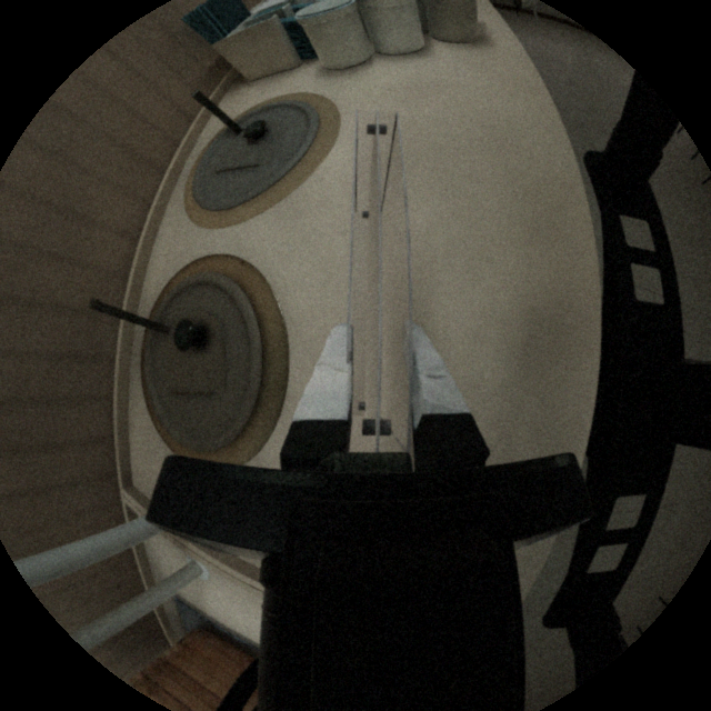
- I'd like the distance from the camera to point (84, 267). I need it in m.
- ~0.279 m
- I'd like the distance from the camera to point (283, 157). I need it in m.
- ~0.317 m
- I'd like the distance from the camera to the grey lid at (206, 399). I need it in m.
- ~0.321 m
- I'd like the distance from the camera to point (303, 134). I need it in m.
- ~0.312 m
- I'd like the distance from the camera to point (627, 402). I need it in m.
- ~0.223 m
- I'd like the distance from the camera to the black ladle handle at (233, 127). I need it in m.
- ~0.338 m
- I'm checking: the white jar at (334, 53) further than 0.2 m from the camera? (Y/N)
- Y
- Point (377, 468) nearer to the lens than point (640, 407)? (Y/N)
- Y
